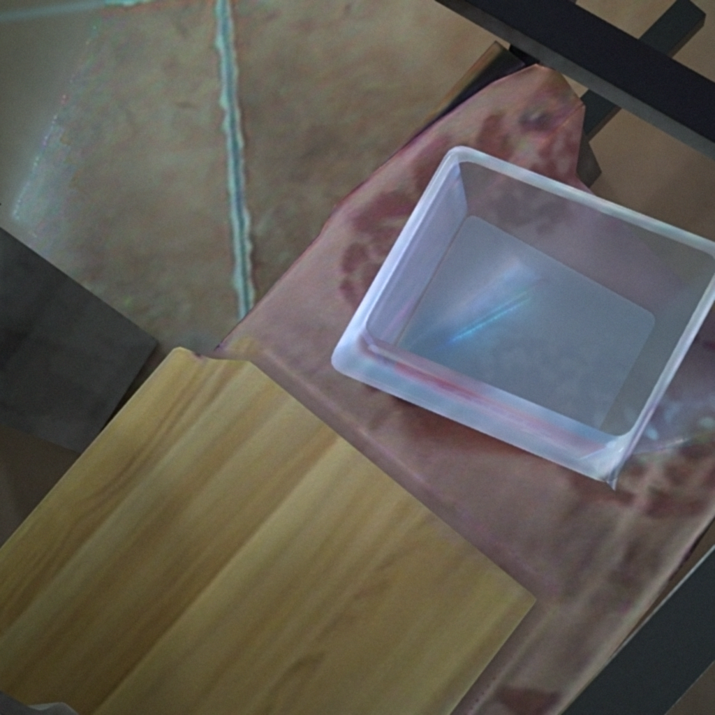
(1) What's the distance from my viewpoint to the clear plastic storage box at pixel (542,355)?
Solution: 106.4cm
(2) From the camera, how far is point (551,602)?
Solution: 103.4cm
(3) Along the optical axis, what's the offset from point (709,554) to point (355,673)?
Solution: 37.9cm
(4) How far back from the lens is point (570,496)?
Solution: 104.5cm
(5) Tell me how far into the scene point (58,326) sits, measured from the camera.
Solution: 132.0cm
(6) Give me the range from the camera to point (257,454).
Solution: 106.8cm
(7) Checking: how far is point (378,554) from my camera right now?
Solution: 104.4cm
